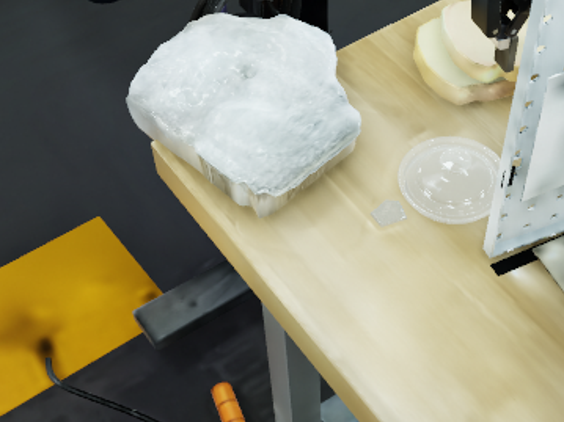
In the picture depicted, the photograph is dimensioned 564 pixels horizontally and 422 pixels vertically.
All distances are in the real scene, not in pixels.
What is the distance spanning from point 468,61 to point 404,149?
0.099 metres

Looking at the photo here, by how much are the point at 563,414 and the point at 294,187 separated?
27.1 centimetres

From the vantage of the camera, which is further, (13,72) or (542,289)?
(13,72)

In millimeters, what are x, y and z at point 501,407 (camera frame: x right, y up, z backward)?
(158, -142, -713)

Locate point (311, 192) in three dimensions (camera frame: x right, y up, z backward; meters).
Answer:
(0.025, 0.016, -0.846)

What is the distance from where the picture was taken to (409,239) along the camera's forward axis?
0.810 meters

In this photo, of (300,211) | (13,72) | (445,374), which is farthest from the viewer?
(13,72)

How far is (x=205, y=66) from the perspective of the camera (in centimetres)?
90.0

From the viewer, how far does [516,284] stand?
77.8cm

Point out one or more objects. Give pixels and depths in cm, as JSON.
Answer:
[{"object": "clear lid", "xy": [431, 182], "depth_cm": 82.2}]

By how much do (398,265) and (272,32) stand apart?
26.5cm

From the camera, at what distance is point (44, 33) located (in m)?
2.090

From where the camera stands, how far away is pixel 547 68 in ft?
2.112

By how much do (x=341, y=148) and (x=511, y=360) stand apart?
222 mm

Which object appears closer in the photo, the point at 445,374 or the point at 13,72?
the point at 445,374

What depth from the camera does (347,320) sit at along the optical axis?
0.765 m

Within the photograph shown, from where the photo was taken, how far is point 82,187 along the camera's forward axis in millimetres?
1833

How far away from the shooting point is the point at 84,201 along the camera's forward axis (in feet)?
5.946
